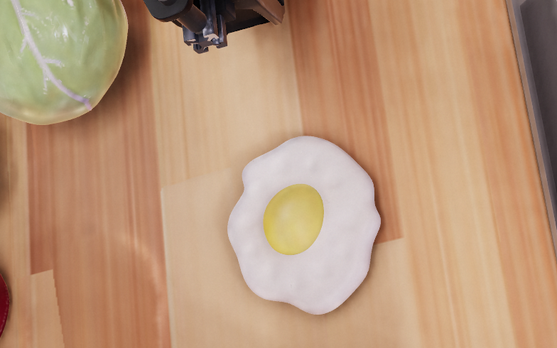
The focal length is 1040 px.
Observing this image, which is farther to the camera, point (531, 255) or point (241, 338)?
point (241, 338)

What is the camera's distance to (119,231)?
1.256ft

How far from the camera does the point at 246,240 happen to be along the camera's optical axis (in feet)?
1.15

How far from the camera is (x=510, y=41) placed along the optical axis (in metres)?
0.33

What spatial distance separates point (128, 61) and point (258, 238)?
0.10 m

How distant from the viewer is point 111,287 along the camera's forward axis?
378mm

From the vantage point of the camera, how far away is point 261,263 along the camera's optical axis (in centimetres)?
34.4

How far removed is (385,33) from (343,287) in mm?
89

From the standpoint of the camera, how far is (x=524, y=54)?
0.44m

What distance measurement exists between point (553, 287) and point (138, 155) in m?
0.16

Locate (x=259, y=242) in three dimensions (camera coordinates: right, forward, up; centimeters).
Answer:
(-0.6, 34.7, -2.3)

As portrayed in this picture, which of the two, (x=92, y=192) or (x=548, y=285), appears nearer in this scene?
(x=548, y=285)

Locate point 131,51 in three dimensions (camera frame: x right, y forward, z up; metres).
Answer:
(-0.056, 0.403, 0.047)

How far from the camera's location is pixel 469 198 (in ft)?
1.06

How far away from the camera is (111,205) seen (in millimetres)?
388

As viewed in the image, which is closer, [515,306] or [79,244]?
[515,306]

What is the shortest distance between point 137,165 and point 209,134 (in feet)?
0.10

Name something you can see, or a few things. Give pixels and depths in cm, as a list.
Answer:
- green toy cabbage [65, 2]: 35.5 cm
